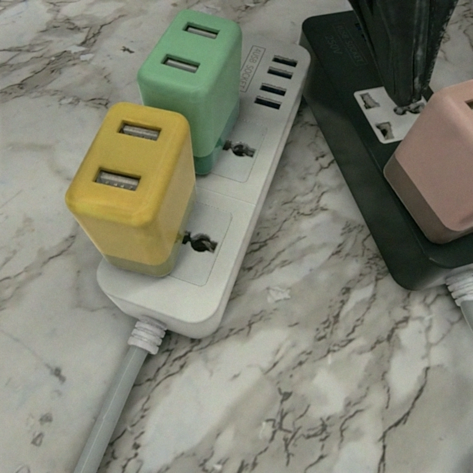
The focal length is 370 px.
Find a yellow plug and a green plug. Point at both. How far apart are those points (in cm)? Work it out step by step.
Yellow plug: at (145, 219), depth ~ 9.9 cm
Green plug: at (175, 81), depth ~ 12.0 cm
Gap across the image ~ 4.6 cm
Depth gap = 12.0 - 9.9 = 2.1 cm
Total distance = sqrt(gap across the image**2 + depth gap**2) = sqrt(4.6**2 + 2.1**2) = 5.1 cm
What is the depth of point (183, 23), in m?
0.13
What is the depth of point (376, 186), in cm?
17.0
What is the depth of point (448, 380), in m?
0.16
